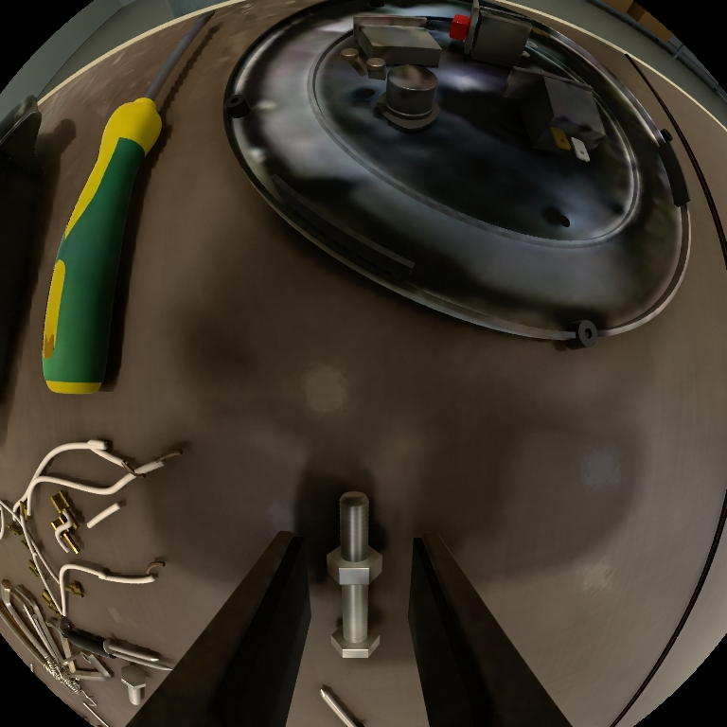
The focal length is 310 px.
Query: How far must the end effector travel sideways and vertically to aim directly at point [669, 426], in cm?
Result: Right: 12.4 centimetres; up: 3.3 centimetres.
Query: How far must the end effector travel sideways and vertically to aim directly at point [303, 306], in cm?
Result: Left: 1.4 centimetres; up: 7.3 centimetres.
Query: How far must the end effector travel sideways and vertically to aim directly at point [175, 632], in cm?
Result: Left: 7.4 centimetres; down: 4.9 centimetres.
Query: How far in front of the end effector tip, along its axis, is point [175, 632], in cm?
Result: 1.0 centimetres.
